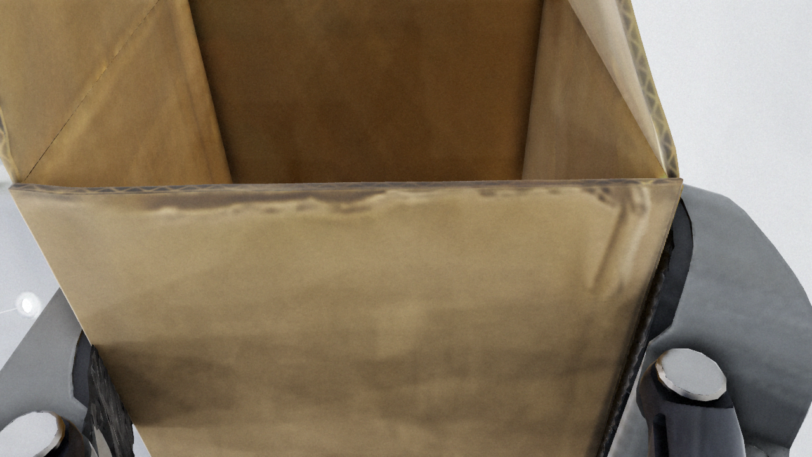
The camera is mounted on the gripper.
**Question:** With a tolerance of 2 centimeters, is the gripper pointed at pixel [172, 164]?
**Answer:** nope

**Question:** With a tolerance of 4 centimeters, is the gripper pointed at pixel [562, 50]?
**Answer:** nope

**Question:** How far should I advance the hand so its fingertips are level with pixel [172, 164]? [centimeters] Tell me briefly.
**Answer:** Something like 0.9 centimeters.

**Question:** is pixel [786, 37] left of the jaws
**Answer:** nope

**Question:** I need the approach-axis distance from the fingertips to pixel [562, 50]. [centimeters] Answer in a sentence.
**Answer:** It's 2.2 centimeters.

**Question:** How far ahead of the fingertips, in the direction they point, is pixel [786, 37]? [centimeters] Tell me briefly.
**Answer:** Close to 14.9 centimeters.

